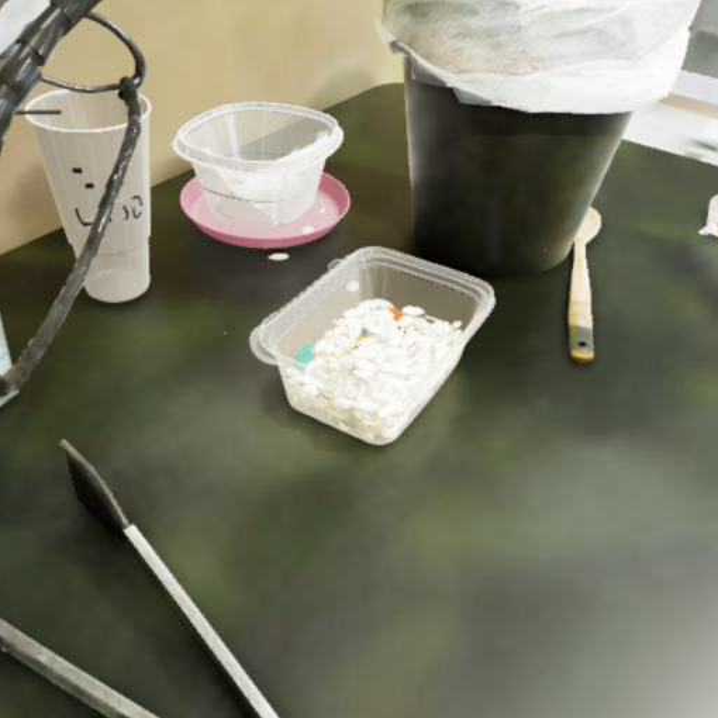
Query: What distance separates point (565,299) from the camera (centimetres)? No need to be exact.
Result: 77 centimetres
Query: I want the one farther from the camera, the wooden spoon at (576,324) or the clear plastic box at (278,328).
Result: the wooden spoon
Query: If I'm looking through this camera, how far away is the clear plastic container at (244,180) (centimetres)? No need to be exact.
Result: 78 centimetres
Query: camera to point (234,644) longer than camera to point (162,249)?
Result: no
Query: Work out which of point (604,348) and point (439,655) is closer to the camera.
Result: point (439,655)
Query: I'd like the distance from the camera to point (370,710). [centimetres] No need to be exact.
Result: 43 centimetres
Query: Checking: how far is point (130,459) from my camera right now (centimetres)? No need to be exact.
Result: 56 centimetres
